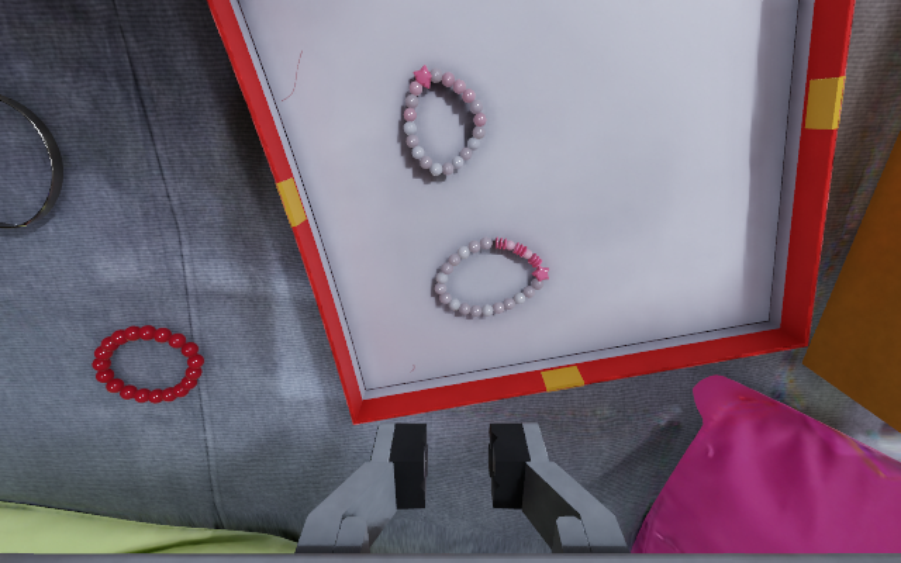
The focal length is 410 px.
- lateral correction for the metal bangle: Left
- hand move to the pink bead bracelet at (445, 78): Left 0.5 cm, up 11.0 cm and forward 11.9 cm
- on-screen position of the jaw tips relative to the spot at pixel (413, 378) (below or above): Below
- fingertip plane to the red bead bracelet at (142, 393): 12.1 cm
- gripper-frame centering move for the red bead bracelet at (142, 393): Left 20.6 cm and down 7.7 cm
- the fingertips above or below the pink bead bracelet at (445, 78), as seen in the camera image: Below
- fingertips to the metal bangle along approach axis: 12.6 cm
